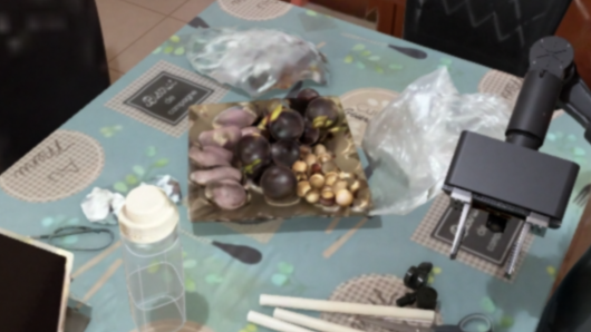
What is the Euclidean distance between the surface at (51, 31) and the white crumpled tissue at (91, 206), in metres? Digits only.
0.58
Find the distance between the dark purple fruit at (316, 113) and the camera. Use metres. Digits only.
1.32
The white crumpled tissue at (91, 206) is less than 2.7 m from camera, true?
Yep.
